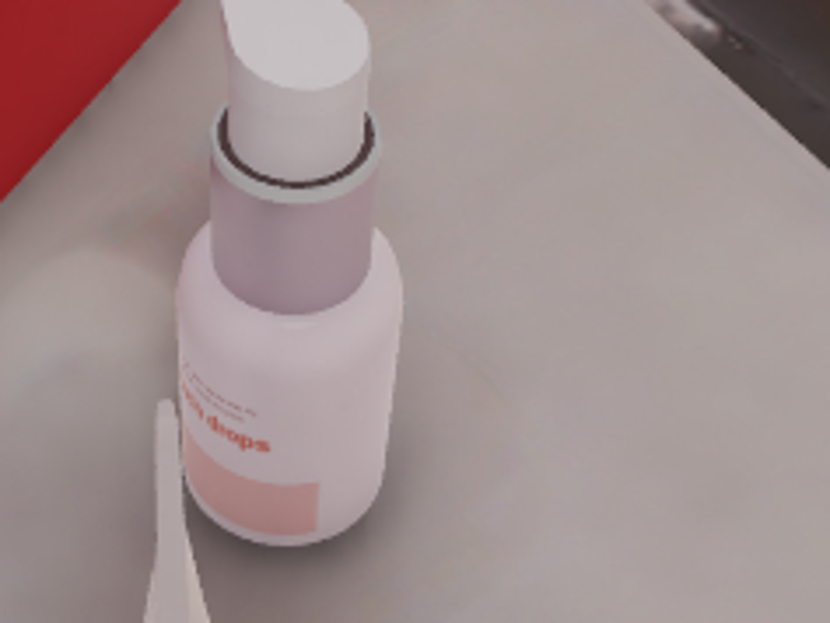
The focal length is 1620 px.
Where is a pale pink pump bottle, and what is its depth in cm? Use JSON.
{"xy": [250, 309], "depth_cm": 25.3}
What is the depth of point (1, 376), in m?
0.321
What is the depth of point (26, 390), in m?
0.319
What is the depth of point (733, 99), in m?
0.372
